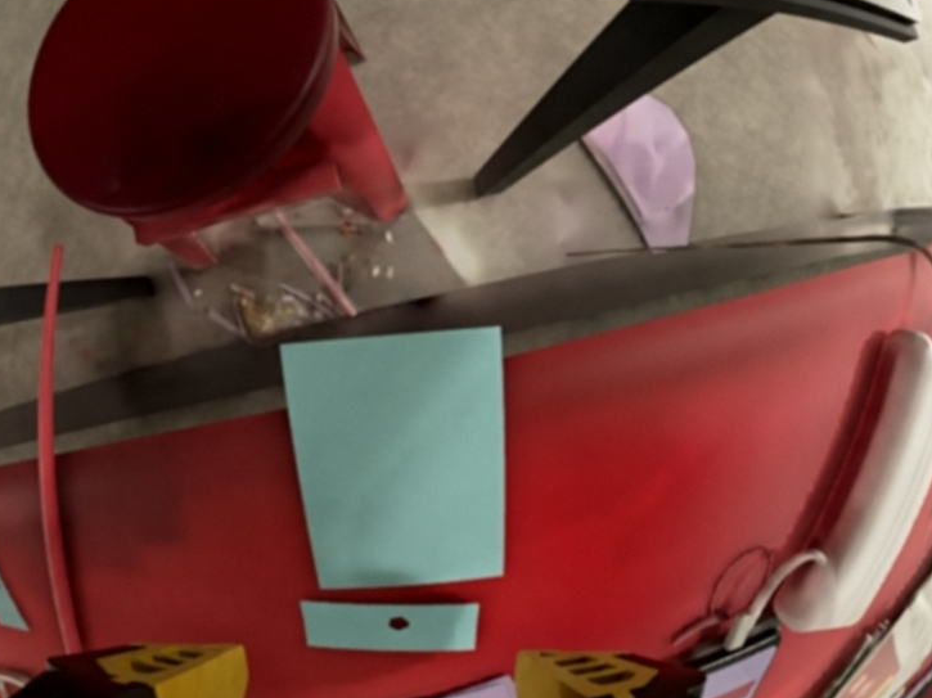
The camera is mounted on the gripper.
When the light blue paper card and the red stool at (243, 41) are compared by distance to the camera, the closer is the light blue paper card.
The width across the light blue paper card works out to 63 mm.
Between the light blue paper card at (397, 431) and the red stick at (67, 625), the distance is 181 mm.
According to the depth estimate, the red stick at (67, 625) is 147 mm from the camera.
